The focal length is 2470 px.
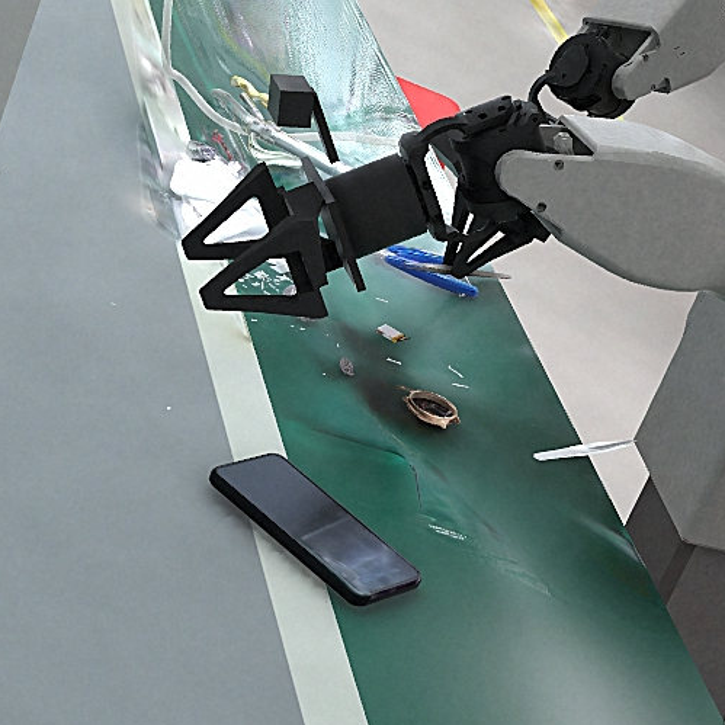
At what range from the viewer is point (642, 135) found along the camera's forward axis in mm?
1663

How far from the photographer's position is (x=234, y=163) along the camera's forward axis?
7.829 ft

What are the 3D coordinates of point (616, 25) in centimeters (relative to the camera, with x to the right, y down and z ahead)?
(22.8, -30.3, 221.8)

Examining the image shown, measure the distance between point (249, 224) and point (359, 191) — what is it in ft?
2.17

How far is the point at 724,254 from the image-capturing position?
5.437 feet

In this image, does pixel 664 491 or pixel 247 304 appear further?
pixel 664 491

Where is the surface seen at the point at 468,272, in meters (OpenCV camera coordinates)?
(0.097, -0.082, 2.257)

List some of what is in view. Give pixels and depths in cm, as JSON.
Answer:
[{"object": "steel tweezers", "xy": [558, 454], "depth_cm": 211.8}, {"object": "jointed light grey tube", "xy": [276, 157], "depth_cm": 244.9}, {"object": "black smartphone", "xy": [374, 564], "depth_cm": 181.8}, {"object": "round watch case", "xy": [445, 410], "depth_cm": 210.6}]

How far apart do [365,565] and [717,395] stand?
408 millimetres

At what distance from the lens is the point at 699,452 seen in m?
2.07

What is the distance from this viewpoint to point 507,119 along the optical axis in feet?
5.32

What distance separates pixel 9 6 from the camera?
0.88 meters

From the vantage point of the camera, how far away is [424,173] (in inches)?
63.47

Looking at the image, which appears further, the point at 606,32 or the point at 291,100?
the point at 606,32

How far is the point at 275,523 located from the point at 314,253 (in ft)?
1.00

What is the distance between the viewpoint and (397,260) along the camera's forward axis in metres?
2.33

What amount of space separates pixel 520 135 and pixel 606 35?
1.981 ft
